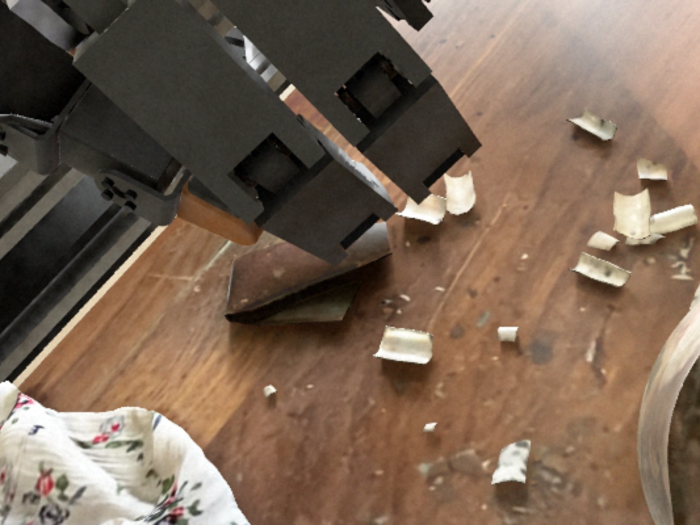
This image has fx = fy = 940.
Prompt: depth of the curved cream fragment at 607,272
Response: 0.305 m

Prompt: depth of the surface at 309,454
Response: 0.294 m

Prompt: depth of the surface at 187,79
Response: 0.201 m

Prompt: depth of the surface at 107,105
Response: 0.301 m

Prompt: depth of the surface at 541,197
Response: 0.334 m

